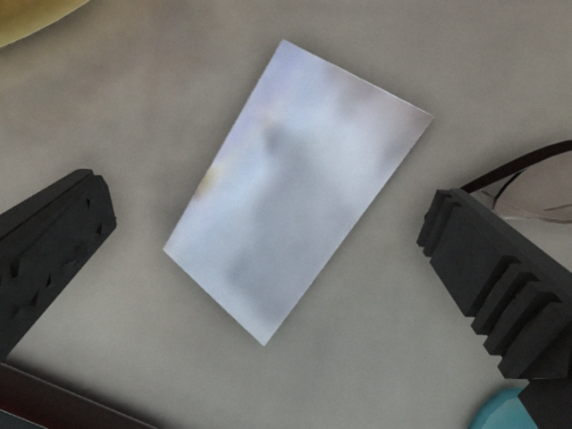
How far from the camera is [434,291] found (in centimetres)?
9.5

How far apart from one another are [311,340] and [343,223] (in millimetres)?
42

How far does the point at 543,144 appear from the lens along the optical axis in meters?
0.088

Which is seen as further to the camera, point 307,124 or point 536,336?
point 307,124

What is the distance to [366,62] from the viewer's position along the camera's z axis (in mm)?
82

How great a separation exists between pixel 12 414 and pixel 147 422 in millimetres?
38

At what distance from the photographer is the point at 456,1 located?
0.265 feet

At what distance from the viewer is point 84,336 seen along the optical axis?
0.092 metres

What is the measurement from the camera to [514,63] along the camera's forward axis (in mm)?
84

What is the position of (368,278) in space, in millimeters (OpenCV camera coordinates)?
(27, 21, 93)

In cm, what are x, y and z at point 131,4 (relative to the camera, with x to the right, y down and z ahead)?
(-4.2, -5.7, 7.7)

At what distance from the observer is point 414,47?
0.269 ft

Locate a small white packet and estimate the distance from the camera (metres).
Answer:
(338, 150), 0.080 metres

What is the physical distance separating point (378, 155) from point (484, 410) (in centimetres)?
9.7

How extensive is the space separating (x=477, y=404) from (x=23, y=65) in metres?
0.181

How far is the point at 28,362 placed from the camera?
9.2 cm

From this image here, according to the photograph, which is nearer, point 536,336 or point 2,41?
point 536,336
